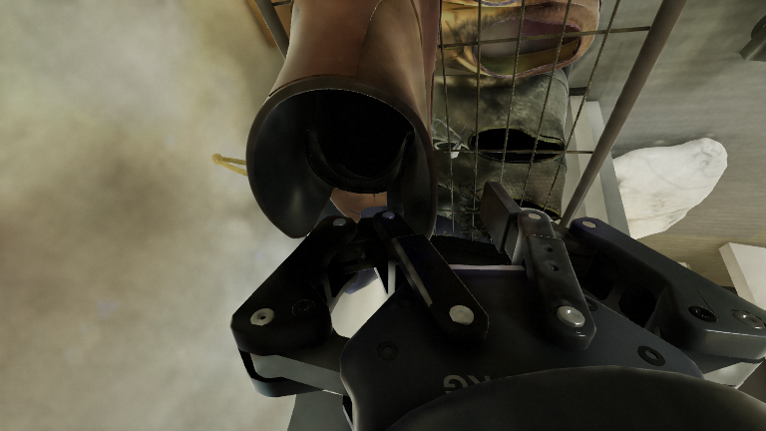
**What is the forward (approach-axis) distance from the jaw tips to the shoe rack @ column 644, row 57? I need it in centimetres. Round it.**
Approx. 9 cm.

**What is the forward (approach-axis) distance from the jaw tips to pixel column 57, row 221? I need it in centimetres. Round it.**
Approx. 12 cm.

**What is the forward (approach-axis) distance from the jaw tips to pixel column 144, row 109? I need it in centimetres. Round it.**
Approx. 26 cm.

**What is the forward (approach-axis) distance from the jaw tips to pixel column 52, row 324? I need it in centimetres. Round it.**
Approx. 7 cm.

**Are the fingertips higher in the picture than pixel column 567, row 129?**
No.

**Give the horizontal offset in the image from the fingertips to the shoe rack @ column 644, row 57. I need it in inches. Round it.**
Right by 6 in.

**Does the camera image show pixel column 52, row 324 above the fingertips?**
No.

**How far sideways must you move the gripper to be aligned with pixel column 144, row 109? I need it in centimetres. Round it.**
Left by 35 cm.

